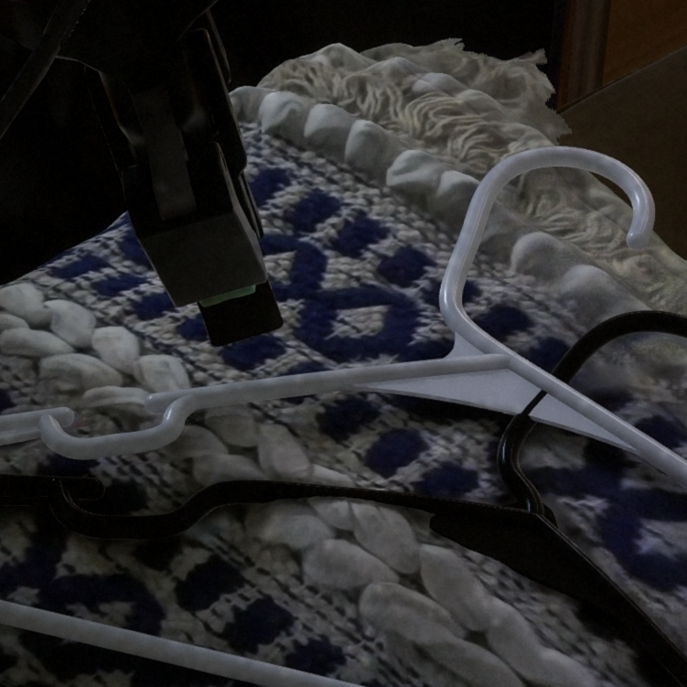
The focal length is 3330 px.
In this picture, how far from the camera is the white coat hanger at 473,372 in centimeters? Leave out the unit.
99.9
Between the white coat hanger at 473,372 and pixel 279,245, what's the distance in centimeters? Leave out the unit.
10.0
Give the depth of the black coat hanger at 484,525 relative to the camera. Report lengths in centimeters. Leave out the unit.
95.9
How far into the scene is pixel 373,234, counting from the camera in centimeters? Leave out the unit.
107.0
how far apart pixel 373,234 and the black coat hanger at 484,525
Report lengths in centimeters. Leave out the unit.
14.5
Depth reading at pixel 603,358 in centimeters? Leave out the unit.
102.6
Depth of pixel 138,111 from the viewer in centimeters? Leave out the unit.
87.2
